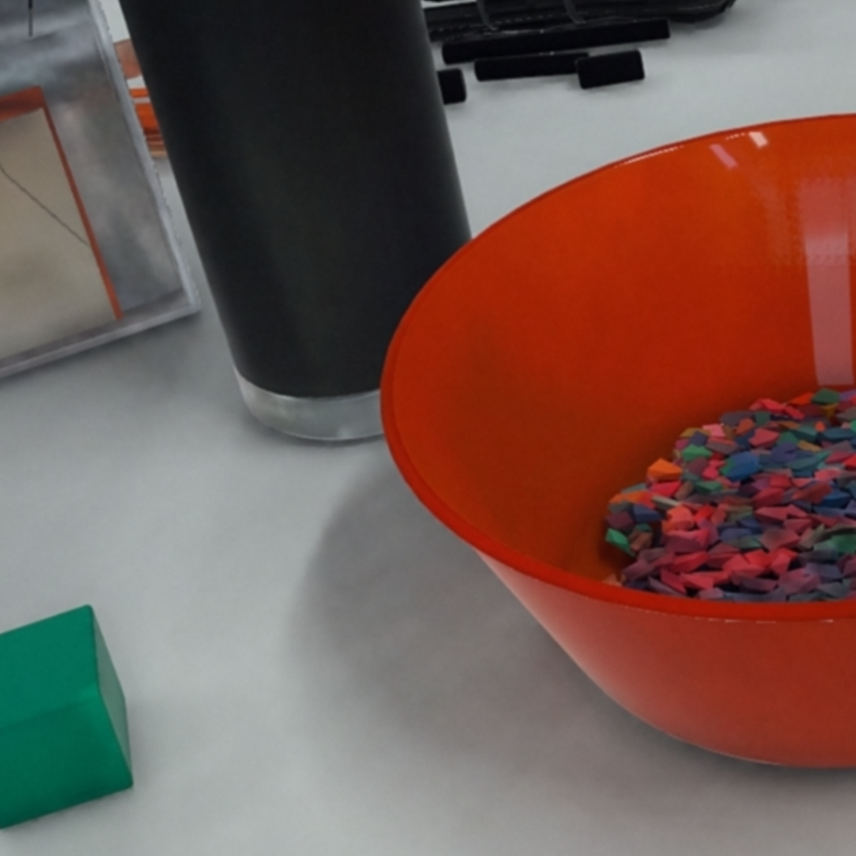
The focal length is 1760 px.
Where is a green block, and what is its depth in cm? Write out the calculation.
Position in the image: (53, 678)
Edge pixels: (13, 629), (72, 806)
Size in pixels = √((72 − 13)² + (806 − 629)²) = 187 px
Physical size ≈ 3.9 cm
Depth = focal length × physical size / size in pixels = 1760 × 3.9 / 187 = 36.7 cm
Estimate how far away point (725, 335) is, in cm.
42.8
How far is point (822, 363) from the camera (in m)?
0.43
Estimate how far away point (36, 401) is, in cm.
51.5
